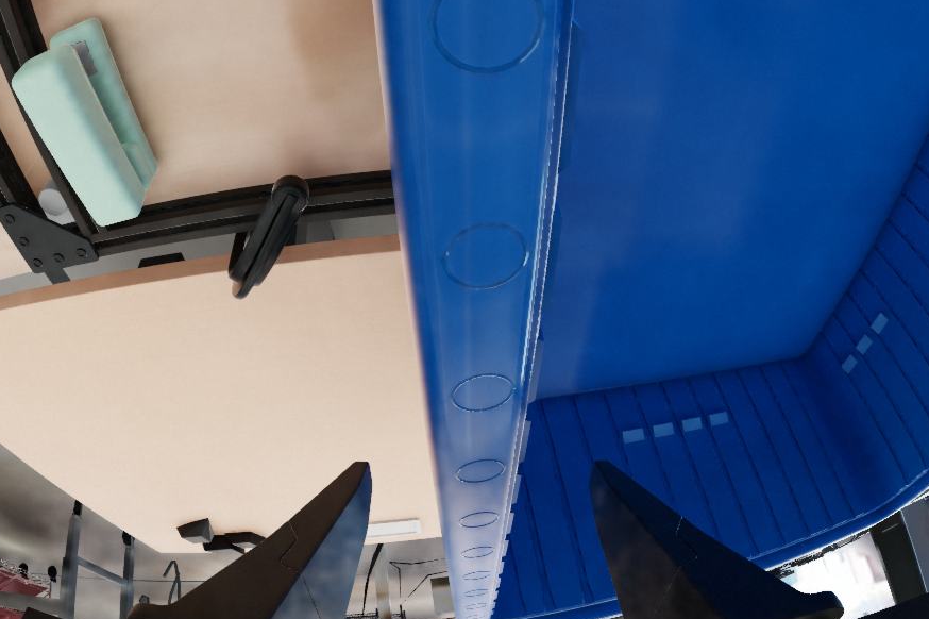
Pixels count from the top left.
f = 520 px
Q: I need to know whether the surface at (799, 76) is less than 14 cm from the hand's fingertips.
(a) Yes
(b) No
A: (b) No
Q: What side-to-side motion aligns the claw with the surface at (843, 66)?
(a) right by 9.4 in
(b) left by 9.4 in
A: (a) right by 9.4 in
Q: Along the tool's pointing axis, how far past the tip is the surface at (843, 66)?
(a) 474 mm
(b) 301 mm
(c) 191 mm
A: (c) 191 mm
